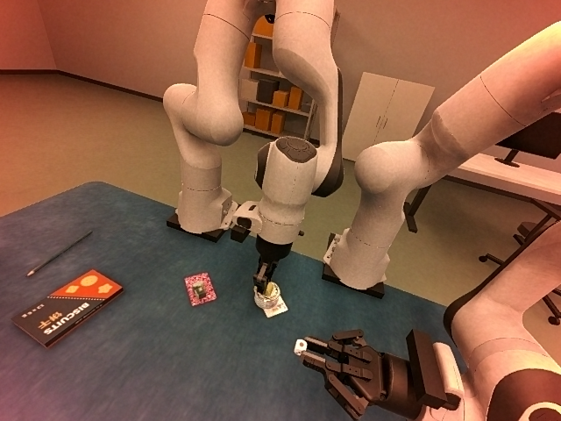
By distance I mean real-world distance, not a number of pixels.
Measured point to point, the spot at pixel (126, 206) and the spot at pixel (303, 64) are 712 mm apart.
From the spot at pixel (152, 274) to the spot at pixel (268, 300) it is 300 mm.
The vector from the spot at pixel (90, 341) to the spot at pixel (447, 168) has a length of 771 mm.
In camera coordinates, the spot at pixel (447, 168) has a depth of 487 mm.
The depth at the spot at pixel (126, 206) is 808 mm.
